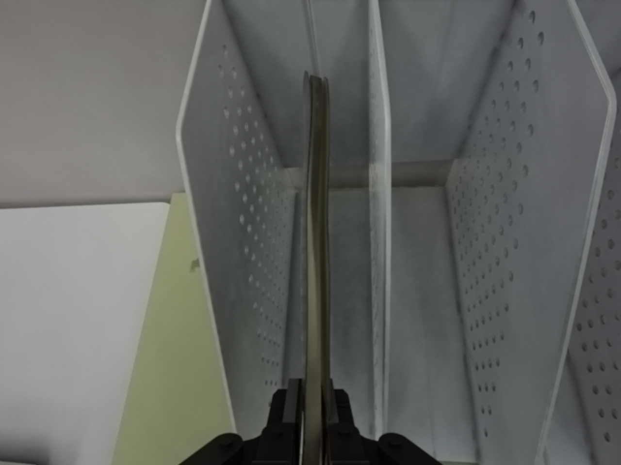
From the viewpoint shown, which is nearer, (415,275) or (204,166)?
(204,166)

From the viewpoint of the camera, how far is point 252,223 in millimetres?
255

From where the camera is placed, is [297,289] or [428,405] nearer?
[428,405]

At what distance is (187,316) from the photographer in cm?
37.2

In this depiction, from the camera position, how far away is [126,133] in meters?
0.347

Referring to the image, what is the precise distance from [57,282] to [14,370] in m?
0.098

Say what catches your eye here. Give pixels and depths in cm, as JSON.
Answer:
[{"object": "thin book", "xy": [316, 222], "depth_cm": 18.0}]

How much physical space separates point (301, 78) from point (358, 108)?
0.050 metres

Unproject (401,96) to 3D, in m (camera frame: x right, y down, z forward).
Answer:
(0.066, -0.098, 0.265)

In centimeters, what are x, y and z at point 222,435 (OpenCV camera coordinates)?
(-3.3, 7.6, 13.8)

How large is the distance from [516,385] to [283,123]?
0.798 ft

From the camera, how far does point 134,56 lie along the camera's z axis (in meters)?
0.265

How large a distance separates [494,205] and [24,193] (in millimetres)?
547

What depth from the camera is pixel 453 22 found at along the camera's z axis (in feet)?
0.697

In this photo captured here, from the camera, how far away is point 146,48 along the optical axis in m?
0.259

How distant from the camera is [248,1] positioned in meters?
0.205

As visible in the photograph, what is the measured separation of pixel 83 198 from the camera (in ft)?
1.567

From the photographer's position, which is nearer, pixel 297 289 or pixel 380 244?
pixel 380 244
